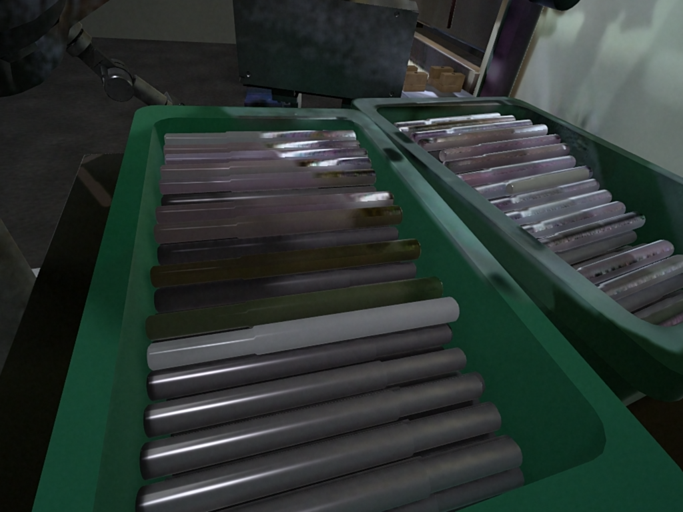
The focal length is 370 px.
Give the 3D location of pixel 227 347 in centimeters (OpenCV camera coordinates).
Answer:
(-4.7, 3.8, 15.4)

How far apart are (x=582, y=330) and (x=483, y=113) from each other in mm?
272

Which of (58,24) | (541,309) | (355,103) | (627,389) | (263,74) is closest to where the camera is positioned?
(58,24)

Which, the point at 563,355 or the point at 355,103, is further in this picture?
the point at 355,103

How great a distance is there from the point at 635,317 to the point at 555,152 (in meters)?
0.205

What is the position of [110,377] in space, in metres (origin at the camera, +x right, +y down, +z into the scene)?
(-0.073, 0.038, 0.117)

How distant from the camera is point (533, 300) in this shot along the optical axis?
20.6 cm

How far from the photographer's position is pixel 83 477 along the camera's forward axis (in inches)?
3.81

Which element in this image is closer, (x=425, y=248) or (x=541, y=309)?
(x=541, y=309)

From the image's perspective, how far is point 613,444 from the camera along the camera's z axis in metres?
0.121

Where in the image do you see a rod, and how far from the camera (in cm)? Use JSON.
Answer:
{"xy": [657, 251], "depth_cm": 25.7}

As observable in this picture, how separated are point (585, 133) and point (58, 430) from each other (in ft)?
1.356

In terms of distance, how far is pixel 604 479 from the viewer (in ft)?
0.369

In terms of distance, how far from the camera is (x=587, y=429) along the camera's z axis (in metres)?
0.133

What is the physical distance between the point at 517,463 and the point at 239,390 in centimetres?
11.2

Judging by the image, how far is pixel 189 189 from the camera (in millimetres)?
227

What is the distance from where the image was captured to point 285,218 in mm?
210

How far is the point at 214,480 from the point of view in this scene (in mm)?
125
